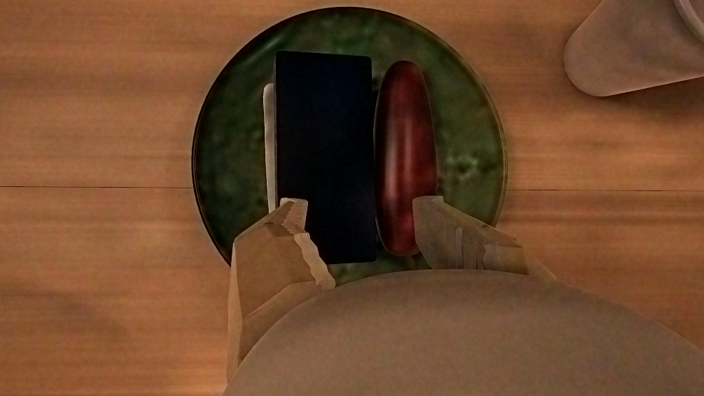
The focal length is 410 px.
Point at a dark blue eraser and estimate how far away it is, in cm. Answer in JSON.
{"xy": [331, 181], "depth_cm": 24.4}
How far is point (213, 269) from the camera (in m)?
0.30
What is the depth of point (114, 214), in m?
0.30
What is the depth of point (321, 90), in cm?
24.3
